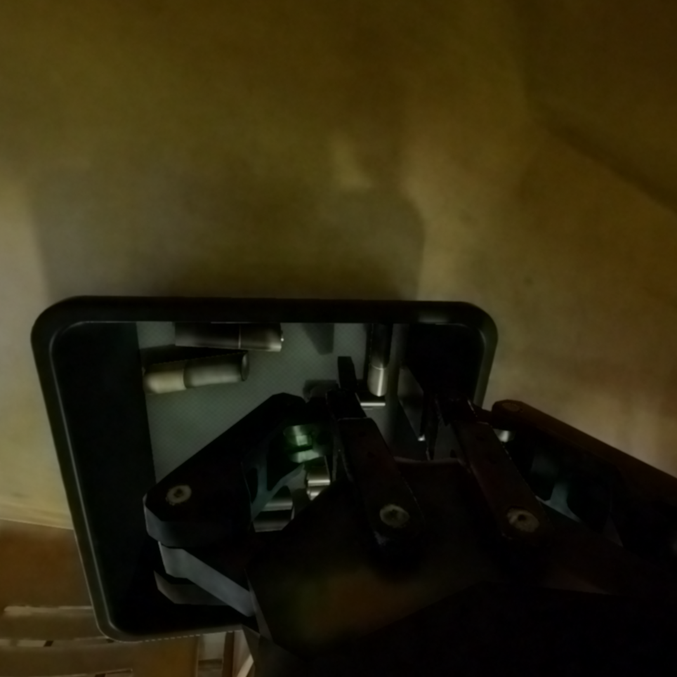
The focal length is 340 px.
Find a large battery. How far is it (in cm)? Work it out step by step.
Pixel: (159, 375)
Endpoints: (142, 380), (249, 366)
Size in pixels = √((249 - 142)² + (380 - 366)²) = 108 px
Actual size ≈ 5.0 cm
Depth = focal length × actual size / size in pixels = 340 × 5.0 / 108 = 15.7 cm
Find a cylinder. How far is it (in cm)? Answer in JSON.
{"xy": [376, 369], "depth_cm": 17.9}
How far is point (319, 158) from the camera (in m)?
0.154
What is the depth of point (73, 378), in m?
0.126
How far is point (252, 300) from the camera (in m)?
0.121
